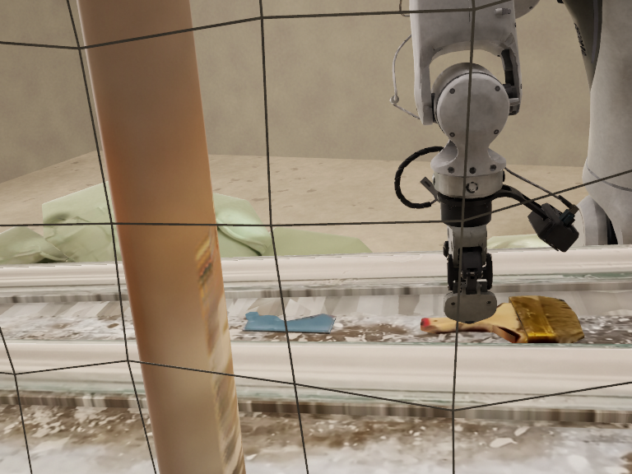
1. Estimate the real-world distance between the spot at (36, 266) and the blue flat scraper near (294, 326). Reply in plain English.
They're about 51.9 cm apart.
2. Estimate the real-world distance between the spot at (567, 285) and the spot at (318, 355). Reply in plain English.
They're about 36.6 cm apart.
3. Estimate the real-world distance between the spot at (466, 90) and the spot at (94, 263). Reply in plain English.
They're about 70.7 cm apart.
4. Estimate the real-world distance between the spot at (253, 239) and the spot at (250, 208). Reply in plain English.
They're about 21.1 cm apart.
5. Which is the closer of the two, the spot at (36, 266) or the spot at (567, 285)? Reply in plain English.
The spot at (567, 285) is nearer.
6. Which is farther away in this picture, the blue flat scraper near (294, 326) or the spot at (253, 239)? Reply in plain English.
The spot at (253, 239) is deeper.
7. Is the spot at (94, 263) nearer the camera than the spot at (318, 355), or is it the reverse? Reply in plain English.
The spot at (318, 355) sits closer.
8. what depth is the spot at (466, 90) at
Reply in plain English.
Somewhere near 64.5 cm.
